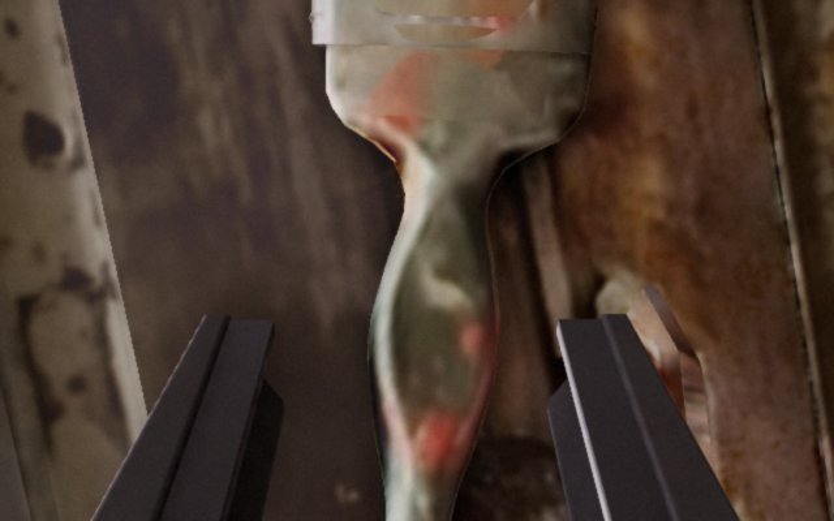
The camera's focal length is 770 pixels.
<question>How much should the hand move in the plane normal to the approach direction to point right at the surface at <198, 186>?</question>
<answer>left 4.3 centimeters and up 2.2 centimeters</answer>
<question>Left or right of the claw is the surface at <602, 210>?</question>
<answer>right</answer>
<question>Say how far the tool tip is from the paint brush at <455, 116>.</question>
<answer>4.4 centimeters</answer>
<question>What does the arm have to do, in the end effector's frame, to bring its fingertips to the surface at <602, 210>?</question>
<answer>right 3.7 centimeters, up 1.8 centimeters and forward 2.5 centimeters</answer>
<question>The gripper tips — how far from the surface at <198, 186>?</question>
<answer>5.5 centimeters</answer>
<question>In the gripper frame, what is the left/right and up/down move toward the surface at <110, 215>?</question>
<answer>left 6.1 centimeters and up 1.7 centimeters</answer>
